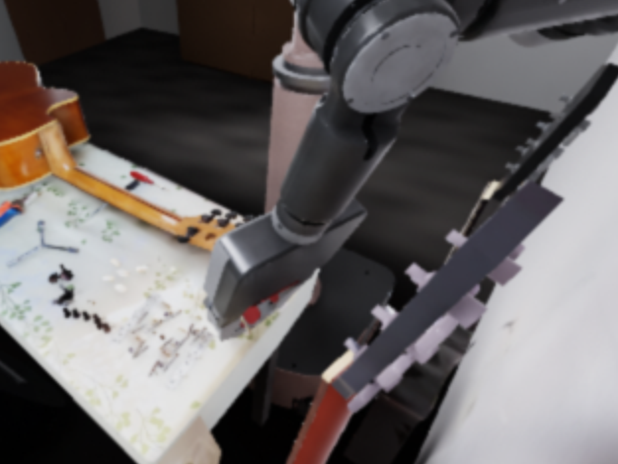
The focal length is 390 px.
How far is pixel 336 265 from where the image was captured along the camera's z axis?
1.261 metres

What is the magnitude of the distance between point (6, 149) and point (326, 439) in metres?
0.770

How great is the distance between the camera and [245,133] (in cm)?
234.1

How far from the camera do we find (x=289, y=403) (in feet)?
3.491

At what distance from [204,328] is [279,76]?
1.533 ft

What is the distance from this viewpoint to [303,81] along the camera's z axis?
27.77 inches

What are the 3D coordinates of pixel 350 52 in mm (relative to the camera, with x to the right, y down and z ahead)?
(15, -86, 205)

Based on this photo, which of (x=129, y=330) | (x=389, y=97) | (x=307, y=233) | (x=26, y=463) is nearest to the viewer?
(x=389, y=97)

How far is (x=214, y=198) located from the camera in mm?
1835

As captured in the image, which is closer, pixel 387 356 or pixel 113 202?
pixel 387 356

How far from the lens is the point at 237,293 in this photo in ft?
1.089

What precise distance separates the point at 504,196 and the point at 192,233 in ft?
1.467

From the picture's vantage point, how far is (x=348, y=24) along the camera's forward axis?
0.215m

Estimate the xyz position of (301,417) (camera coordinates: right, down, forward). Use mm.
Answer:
(-36, 534, 1121)

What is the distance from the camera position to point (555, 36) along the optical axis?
408 mm

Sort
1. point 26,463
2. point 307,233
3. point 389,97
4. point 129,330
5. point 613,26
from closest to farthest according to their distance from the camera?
point 389,97 < point 307,233 < point 613,26 < point 129,330 < point 26,463

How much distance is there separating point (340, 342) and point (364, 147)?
34.45 inches

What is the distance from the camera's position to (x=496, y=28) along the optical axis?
0.270 metres

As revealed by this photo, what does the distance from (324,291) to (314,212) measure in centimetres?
90.3

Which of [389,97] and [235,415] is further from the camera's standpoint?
[235,415]

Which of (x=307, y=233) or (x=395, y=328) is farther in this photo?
(x=307, y=233)

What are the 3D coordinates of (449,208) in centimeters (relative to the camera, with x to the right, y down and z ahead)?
(56.7, -9.6, 197.9)

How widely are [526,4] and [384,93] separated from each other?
0.091 metres
